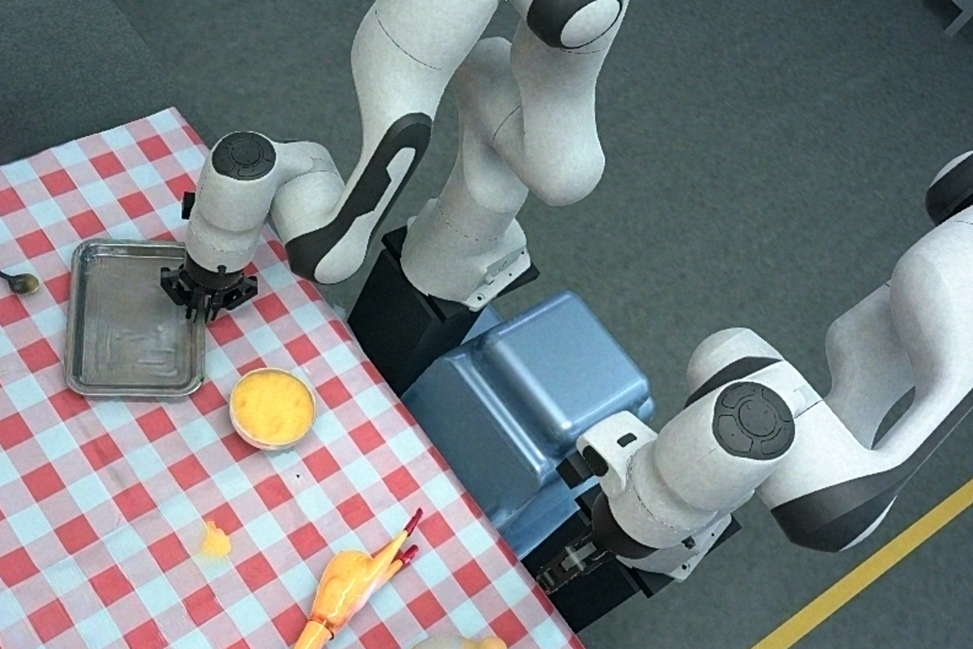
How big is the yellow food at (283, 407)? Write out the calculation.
Physical span ≈ 10.6 cm
Edge pixels: (233, 407), (312, 407)
Apparent span = 312 - 233 = 79 px
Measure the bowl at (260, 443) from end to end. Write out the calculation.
Physical span ≈ 11.8 cm
Edge pixels: (229, 409), (316, 409)
Apparent span = 316 - 229 = 87 px
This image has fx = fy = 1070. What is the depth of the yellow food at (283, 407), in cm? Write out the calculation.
Distance = focal length * physical span / apparent span = 1070 * 10.6 / 79 = 143.6 cm
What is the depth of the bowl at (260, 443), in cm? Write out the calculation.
Distance = focal length * physical span / apparent span = 1070 * 11.8 / 87 = 145.1 cm
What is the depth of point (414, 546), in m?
1.423
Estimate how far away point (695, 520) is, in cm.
93.6
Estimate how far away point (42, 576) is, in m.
1.274
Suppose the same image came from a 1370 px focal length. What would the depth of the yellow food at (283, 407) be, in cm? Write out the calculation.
Distance = focal length * physical span / apparent span = 1370 * 10.6 / 79 = 183.8 cm
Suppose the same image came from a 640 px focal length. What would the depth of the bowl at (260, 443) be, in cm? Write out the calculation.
Distance = focal length * physical span / apparent span = 640 * 11.8 / 87 = 86.8 cm
